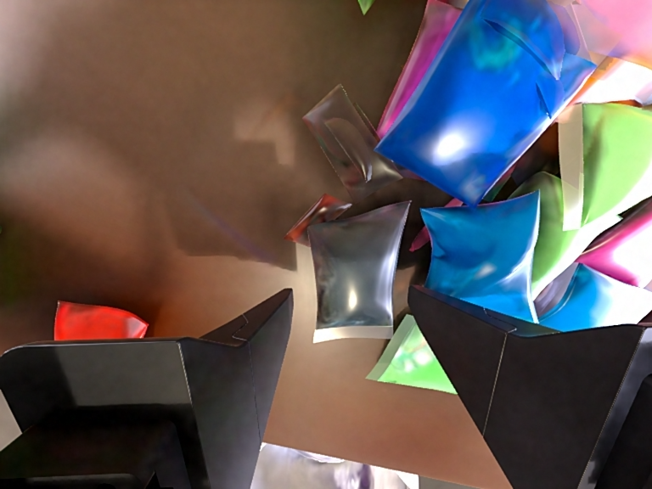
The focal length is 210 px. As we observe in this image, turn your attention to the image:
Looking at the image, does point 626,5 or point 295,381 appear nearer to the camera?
point 626,5

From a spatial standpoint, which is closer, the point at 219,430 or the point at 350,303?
the point at 219,430

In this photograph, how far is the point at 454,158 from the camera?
3.39 inches

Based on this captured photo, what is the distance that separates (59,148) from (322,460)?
2.515 feet

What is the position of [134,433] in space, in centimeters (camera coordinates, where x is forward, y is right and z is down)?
(3.3, -3.0, 3.0)

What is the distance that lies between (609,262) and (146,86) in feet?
0.83

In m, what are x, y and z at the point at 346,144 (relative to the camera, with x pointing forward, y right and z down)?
(0.094, 0.009, -0.045)

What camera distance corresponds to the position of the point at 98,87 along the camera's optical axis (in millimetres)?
99

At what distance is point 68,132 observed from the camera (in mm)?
103

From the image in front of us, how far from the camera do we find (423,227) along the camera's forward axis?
12.0 cm

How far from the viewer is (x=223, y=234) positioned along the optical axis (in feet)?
0.39

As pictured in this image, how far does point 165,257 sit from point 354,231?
0.11 m

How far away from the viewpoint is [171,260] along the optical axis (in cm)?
12.2

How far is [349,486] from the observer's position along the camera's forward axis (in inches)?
19.46

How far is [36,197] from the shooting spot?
0.365 feet

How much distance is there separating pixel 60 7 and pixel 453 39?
0.16 meters

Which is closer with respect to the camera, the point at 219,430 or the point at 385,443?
the point at 219,430
